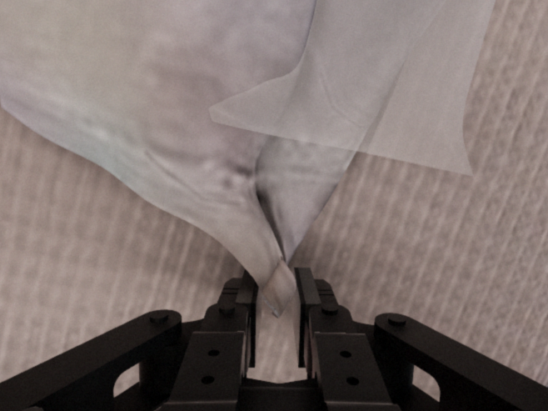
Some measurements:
1. From this vantage point, how far off is the translucent plastic bag @ (377, 78)?
[a] 21 cm [b] 12 cm
[b] 12 cm
2. what is distance of the spot at pixel (67, 111) to the camera
[a] 14 cm [b] 8 cm [c] 25 cm [d] 4 cm
[a] 14 cm
3. the depth at the spot at pixel (442, 403)?
[a] 32 cm [b] 17 cm [c] 9 cm
[c] 9 cm
4. What depth does the camera see the spot at pixel (234, 385) at?
[a] 3 cm [b] 7 cm
[b] 7 cm
5. Which has more distance from the camera: the spot at pixel (302, 235) or the spot at pixel (346, 327)?
[a] the spot at pixel (346, 327) [b] the spot at pixel (302, 235)
[b] the spot at pixel (302, 235)
6. In the actual world, the spot at pixel (302, 235) is how far from the translucent plastic bag @ (377, 78)?
[a] 4 cm [b] 7 cm
[b] 7 cm
7. Compute the depth of the spot at pixel (202, 38) in camera coordinates.
[a] 11 cm [b] 19 cm
[a] 11 cm
